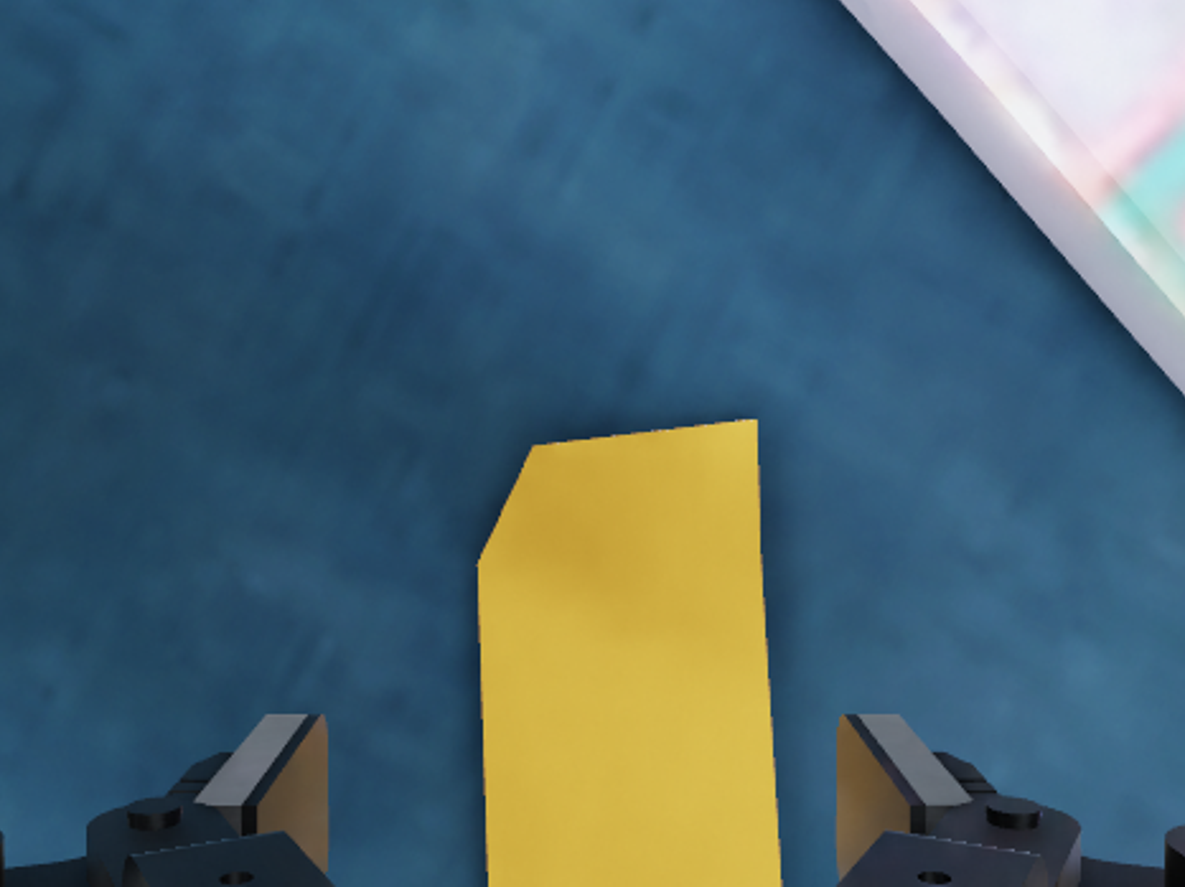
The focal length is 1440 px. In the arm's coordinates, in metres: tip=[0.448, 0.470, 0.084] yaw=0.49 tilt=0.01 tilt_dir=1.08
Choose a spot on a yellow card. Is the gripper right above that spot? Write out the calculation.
Yellow card: at (624, 641)
Going straight down, the gripper lands at: (578, 667)
Gap right in the image: about 0.008 m
Gap up in the image: about 0.005 m
Image right, in the arm's axes = (cos(yaw), sin(yaw)) = (cos(0.49), sin(0.49)) = (0.882, 0.471)
Image up, in the arm's axes = (-sin(yaw), cos(yaw)) = (-0.471, 0.882)
Move = gap right * image right + gap up * image up = 0.008 * (0.882, 0.471) + 0.005 * (-0.471, 0.882) = (0.005, 0.008) m
Goal = tip + move = (0.448, 0.470) + (0.005, 0.008) = (0.453, 0.478) m
Length of the move = sqrt(0.005^2 + 0.008^2) = 0.009 m
Lined up (within 0.02 m)? 0.009 < 0.02, so yes
